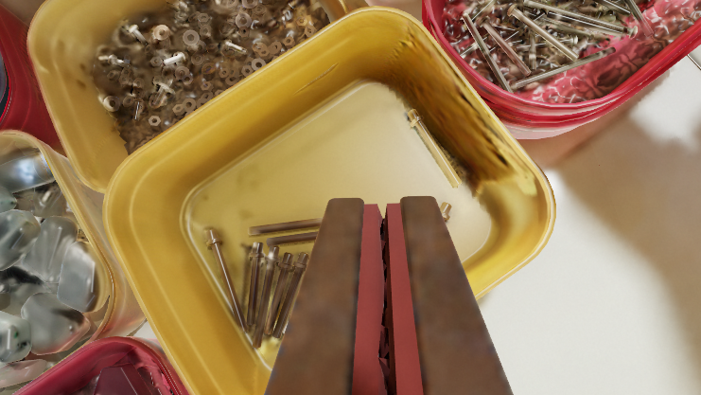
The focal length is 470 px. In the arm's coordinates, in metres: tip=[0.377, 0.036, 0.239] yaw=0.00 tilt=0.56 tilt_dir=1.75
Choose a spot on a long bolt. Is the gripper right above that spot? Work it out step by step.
Long bolt: pixel (295, 278)
Spot straight below the gripper: (423, 271)
Offset right in the picture ≈ -0.077 m
Offset up in the picture ≈ -0.004 m
Picture right, in the arm's axes = (cos(yaw), sin(yaw)) = (cos(0.00), sin(0.00)) = (1.000, 0.000)
Picture up, in the arm's axes = (-sin(yaw), cos(yaw)) = (0.000, 1.000)
Move = offset right × picture right + offset up × picture up = -0.077 × (1.000, 0.000) + (-0.004) × (0.000, 1.000) = (-0.077, -0.004) m
Target = tip + move = (0.377, 0.036) + (-0.077, -0.004) = (0.300, 0.032) m
Distance to move = √((-0.077)² + (-0.004)²) = 0.077 m
Lined up (within 0.02 m)? 0.077 ≥ 0.02, so no
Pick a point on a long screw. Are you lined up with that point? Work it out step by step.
Long screw: pixel (600, 53)
Spot straight below the gripper: (423, 271)
Offset right in the picture ≈ 0.108 m
Offset up in the picture ≈ 0.121 m
Picture right, in the arm's axes = (cos(yaw), sin(yaw)) = (cos(0.00), sin(0.00)) = (1.000, 0.000)
Picture up, in the arm's axes = (-sin(yaw), cos(yaw)) = (0.000, 1.000)
Move = offset right × picture right + offset up × picture up = 0.108 × (1.000, 0.000) + 0.121 × (0.000, 1.000) = (0.108, 0.121) m
Target = tip + move = (0.377, 0.036) + (0.108, 0.121) = (0.485, 0.157) m
Distance to move = √(0.108² + 0.121²) = 0.162 m
Lined up (within 0.02 m)? 0.162 ≥ 0.02, so no
